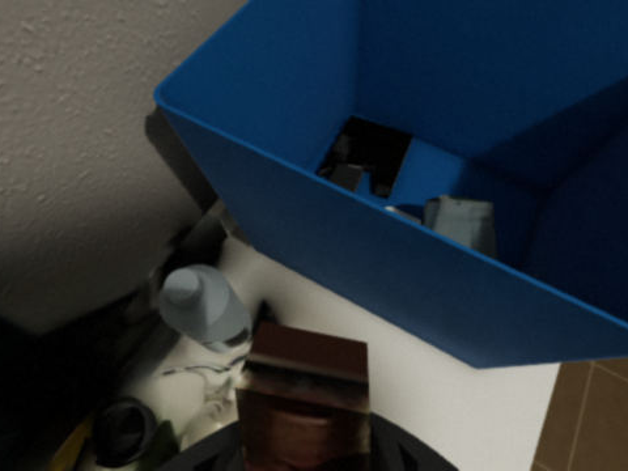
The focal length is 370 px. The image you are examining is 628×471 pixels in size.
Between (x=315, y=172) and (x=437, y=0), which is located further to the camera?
(x=315, y=172)

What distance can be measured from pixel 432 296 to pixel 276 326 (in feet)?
0.724

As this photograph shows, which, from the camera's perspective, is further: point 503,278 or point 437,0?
point 437,0

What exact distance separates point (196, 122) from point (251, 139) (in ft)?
0.471

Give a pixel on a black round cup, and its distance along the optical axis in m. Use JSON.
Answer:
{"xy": [122, 423], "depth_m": 0.410}

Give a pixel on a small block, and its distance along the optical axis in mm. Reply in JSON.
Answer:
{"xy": [305, 401], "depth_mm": 80}

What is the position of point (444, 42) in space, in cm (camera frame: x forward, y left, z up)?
(43.0, -15.4, 22.8)

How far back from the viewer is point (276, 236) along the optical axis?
1.257 ft

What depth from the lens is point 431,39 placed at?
43.6cm

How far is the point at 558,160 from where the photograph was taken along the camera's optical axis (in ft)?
1.527

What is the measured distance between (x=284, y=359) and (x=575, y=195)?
0.459 meters

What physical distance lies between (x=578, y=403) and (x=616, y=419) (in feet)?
0.383

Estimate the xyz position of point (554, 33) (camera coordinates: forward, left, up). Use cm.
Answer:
(36.2, -24.3, 20.5)

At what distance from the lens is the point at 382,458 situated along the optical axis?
0.080m

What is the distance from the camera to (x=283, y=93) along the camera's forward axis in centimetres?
40.8

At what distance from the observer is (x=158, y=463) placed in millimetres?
392

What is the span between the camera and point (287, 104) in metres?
0.425

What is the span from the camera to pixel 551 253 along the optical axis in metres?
0.401

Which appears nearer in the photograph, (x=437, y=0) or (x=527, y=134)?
(x=437, y=0)
